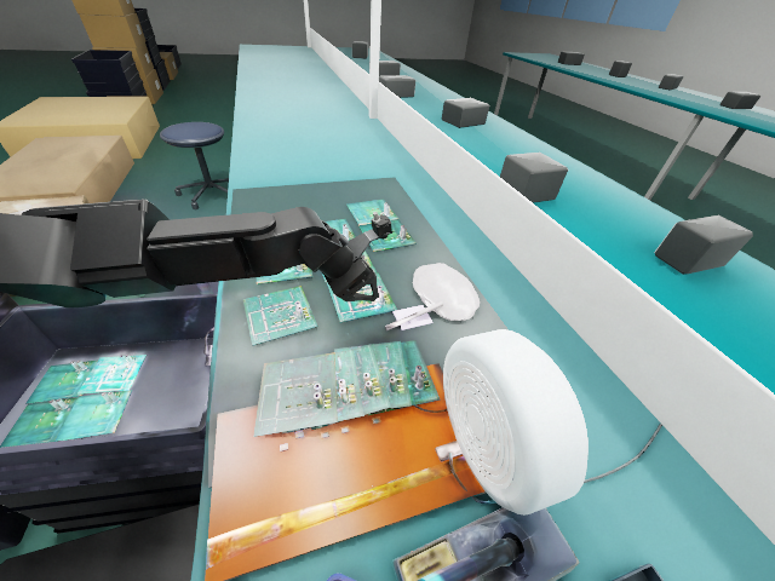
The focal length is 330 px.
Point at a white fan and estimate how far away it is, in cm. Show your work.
Pixel: (493, 430)
Edge pixels: (505, 508), (523, 336)
Size in pixels = sqrt((523 - 505)^2 + (508 - 336)^2) = 173 px
Actual size ≈ 19.0 cm
Distance from the camera = focal length * actual size / size in pixels = 330 * 19.0 / 173 = 36.2 cm
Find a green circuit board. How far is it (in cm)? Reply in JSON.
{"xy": [97, 407], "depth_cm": 87.2}
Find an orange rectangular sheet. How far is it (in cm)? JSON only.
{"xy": [309, 483], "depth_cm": 44.2}
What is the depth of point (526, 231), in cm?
78.0
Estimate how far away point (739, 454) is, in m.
0.449
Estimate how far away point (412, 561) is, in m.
0.374
